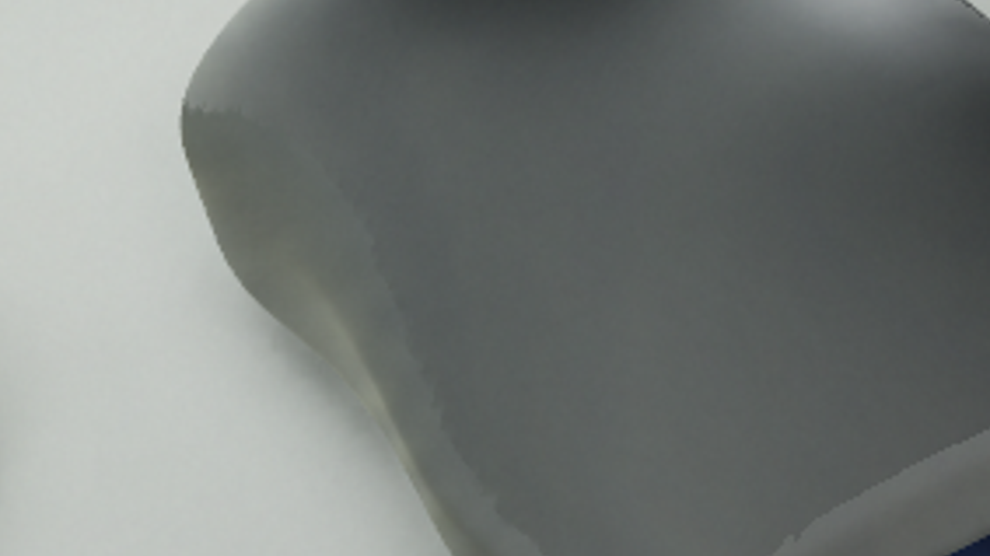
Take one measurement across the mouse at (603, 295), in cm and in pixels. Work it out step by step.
Physical size ≈ 6.4 cm
Edge pixels: (397, 454), (976, 10)
Apparent size = sqrt((976 - 397)^2 + (454 - 10)^2) = 730 px
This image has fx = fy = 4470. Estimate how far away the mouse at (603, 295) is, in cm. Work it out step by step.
Depth = focal length * physical size / apparent size = 4470 * 6.4 / 730 = 39.2 cm
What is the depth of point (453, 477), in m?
0.368
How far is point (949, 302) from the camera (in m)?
0.364
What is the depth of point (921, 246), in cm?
36.7
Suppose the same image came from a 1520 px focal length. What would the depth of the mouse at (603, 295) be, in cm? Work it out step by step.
Depth = focal length * physical size / apparent size = 1520 * 6.4 / 730 = 13.3 cm
